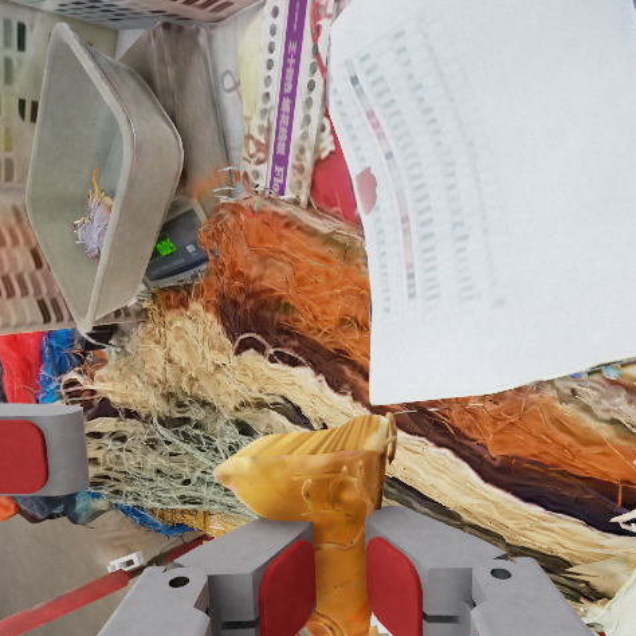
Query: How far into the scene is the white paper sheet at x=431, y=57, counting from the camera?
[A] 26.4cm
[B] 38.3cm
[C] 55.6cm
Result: [B]
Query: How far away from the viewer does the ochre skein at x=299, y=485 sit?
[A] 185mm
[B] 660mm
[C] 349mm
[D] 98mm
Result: [A]
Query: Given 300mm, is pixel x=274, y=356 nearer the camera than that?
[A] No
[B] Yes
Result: [A]
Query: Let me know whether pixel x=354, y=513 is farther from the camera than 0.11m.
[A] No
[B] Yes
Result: [B]
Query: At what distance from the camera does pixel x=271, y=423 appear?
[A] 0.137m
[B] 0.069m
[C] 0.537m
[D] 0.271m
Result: [C]
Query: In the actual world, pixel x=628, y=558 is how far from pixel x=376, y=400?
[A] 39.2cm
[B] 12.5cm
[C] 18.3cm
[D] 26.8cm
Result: [C]
